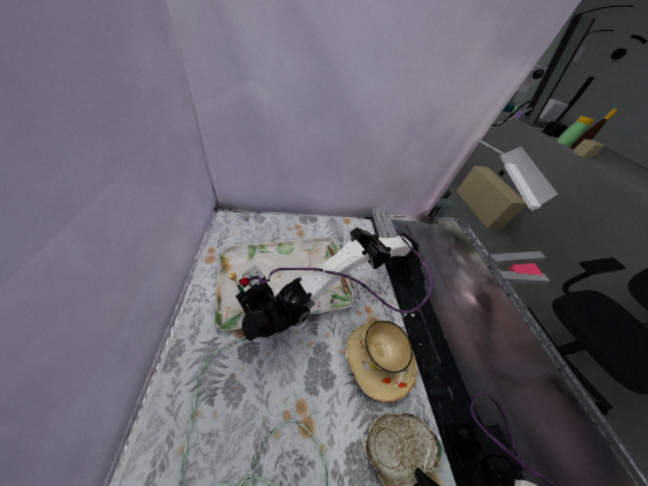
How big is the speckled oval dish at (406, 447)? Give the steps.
Real size ≈ 16.6 cm
Edges: (372, 464), (431, 430)
Size in pixels = √((431 − 372)² + (464 − 430)²) = 68 px
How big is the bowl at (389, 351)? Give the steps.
Real size ≈ 12.7 cm
Edges: (365, 346), (411, 346)
Size in pixels = 411 − 365 = 46 px
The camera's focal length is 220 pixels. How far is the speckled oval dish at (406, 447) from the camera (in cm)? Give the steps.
Depth = focal length × real size / size in pixels = 220 × 16.6 / 68 = 53.7 cm
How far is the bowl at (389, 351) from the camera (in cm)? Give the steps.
Depth = focal length × real size / size in pixels = 220 × 12.7 / 46 = 60.7 cm
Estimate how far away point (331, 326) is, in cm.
69.4
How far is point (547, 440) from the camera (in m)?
0.579
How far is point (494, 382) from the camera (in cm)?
65.7
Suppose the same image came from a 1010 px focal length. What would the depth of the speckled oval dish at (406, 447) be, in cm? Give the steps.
Depth = focal length × real size / size in pixels = 1010 × 16.6 / 68 = 246.6 cm
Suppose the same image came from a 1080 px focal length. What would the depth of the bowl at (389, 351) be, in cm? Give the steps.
Depth = focal length × real size / size in pixels = 1080 × 12.7 / 46 = 298.2 cm
